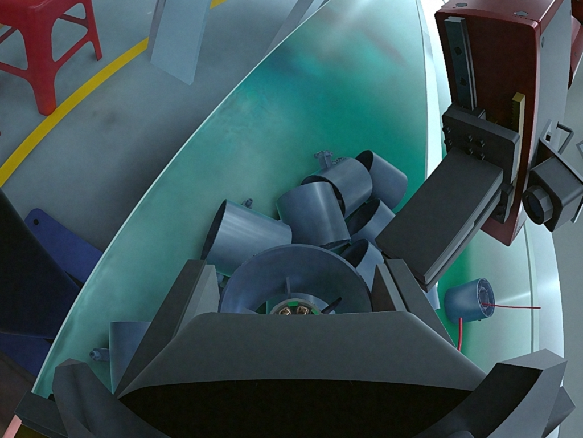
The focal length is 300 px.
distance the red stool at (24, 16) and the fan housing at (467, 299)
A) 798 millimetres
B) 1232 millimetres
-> B
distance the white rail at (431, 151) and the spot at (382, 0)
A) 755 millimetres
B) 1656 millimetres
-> A
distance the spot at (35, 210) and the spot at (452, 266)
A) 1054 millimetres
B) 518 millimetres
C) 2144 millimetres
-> A
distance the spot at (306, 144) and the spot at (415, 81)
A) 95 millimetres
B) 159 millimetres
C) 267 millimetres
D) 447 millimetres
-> D
